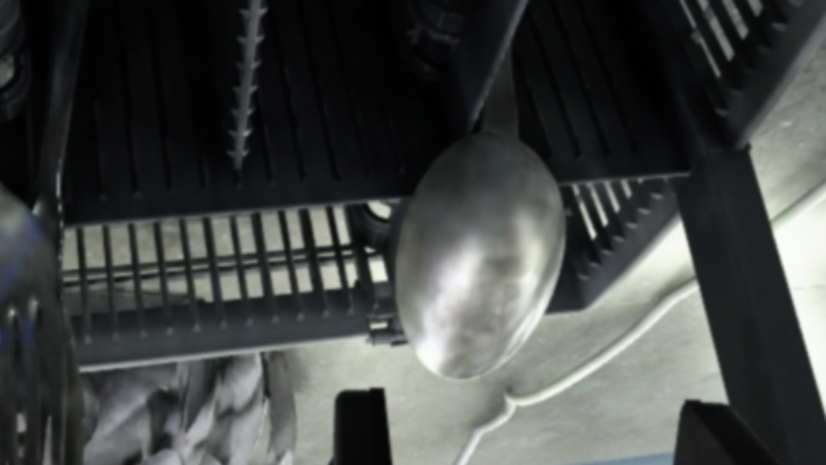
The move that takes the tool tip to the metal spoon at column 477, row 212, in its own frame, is 1 millimetre to the left, 24 millimetres up and 59 millimetres forward.
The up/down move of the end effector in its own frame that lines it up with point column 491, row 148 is 36 millimetres up.
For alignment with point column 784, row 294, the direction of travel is right.
